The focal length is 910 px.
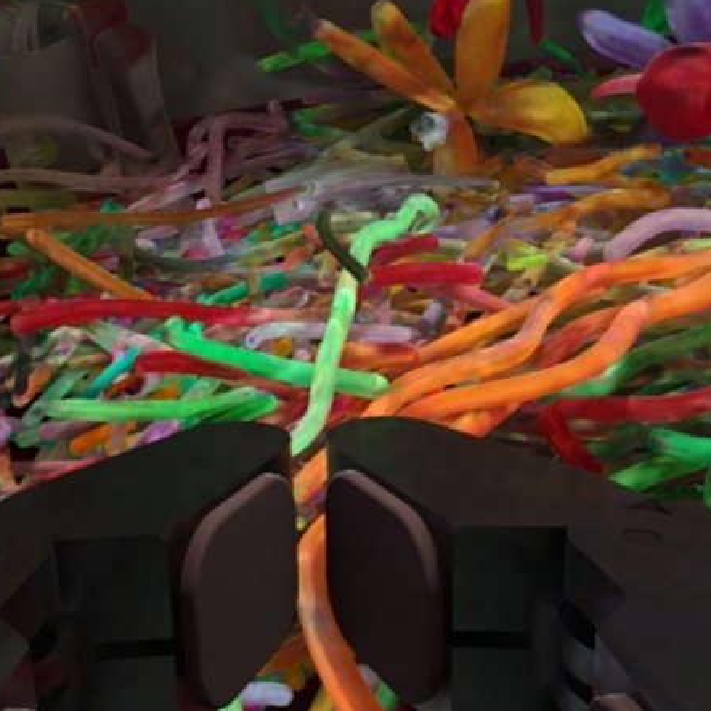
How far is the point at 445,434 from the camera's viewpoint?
0.501ft

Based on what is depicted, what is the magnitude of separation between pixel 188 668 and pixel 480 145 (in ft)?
0.967

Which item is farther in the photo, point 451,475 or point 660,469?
point 660,469

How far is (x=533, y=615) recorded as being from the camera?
12.1 cm

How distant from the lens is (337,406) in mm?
256

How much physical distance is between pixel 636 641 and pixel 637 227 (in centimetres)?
20.1

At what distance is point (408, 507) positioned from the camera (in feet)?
0.418

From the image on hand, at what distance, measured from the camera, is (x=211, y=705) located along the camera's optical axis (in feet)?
0.413

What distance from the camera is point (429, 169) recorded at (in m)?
0.377

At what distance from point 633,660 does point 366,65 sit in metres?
0.298

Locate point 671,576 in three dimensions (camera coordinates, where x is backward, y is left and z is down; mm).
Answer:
(-102, -35, 24)

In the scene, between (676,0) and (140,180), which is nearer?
(676,0)

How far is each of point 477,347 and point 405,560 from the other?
152mm

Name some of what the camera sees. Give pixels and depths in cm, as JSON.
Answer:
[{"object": "red bud", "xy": [682, 113], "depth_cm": 29.3}, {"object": "yellow orange flower", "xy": [394, 68], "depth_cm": 34.5}]

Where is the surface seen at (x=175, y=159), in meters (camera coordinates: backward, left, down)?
(-0.443, 0.089, -0.097)

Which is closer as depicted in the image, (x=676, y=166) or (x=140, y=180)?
(x=676, y=166)

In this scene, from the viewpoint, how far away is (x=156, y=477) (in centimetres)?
13.5

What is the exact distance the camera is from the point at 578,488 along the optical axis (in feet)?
0.427
